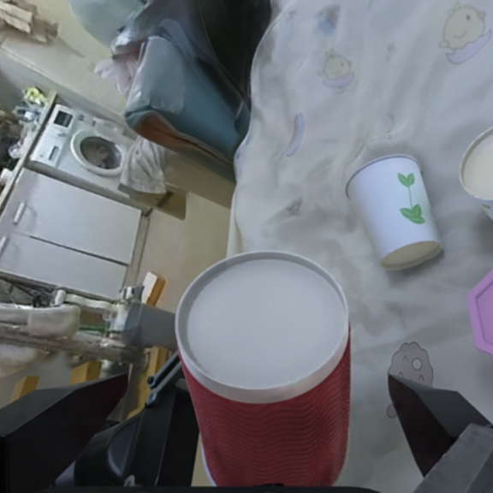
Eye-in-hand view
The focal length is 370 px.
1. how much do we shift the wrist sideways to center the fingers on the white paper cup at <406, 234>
Right by 10 cm.
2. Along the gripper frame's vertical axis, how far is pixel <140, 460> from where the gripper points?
Down by 8 cm.
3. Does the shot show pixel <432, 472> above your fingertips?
No.
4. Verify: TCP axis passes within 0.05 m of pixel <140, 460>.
No.
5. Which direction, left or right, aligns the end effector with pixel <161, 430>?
Left.
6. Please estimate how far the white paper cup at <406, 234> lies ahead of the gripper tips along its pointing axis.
14 cm.
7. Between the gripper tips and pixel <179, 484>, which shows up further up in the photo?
The gripper tips.
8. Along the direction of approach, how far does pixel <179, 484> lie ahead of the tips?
6 cm.
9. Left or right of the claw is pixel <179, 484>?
Left.
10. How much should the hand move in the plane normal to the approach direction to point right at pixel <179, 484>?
Left by 5 cm, down by 9 cm.
